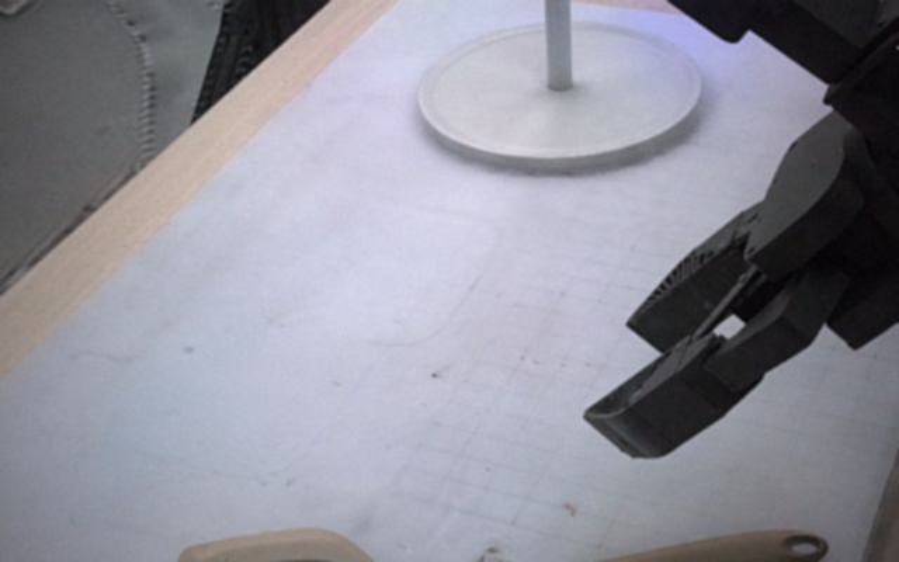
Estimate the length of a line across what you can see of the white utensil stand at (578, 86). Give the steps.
Physical span: about 21.0 cm
Opposite edges: (418, 86), (703, 86)
Apparent span = 703 - 418 = 285 px
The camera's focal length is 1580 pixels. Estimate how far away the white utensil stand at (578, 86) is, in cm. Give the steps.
Distance from the camera = focal length * physical span / apparent span = 1580 * 21.0 / 285 = 116.4 cm
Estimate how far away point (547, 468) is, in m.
0.841
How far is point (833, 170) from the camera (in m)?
0.539
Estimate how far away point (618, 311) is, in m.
0.951
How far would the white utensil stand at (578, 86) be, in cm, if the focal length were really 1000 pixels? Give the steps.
Distance from the camera = focal length * physical span / apparent span = 1000 * 21.0 / 285 = 73.7 cm
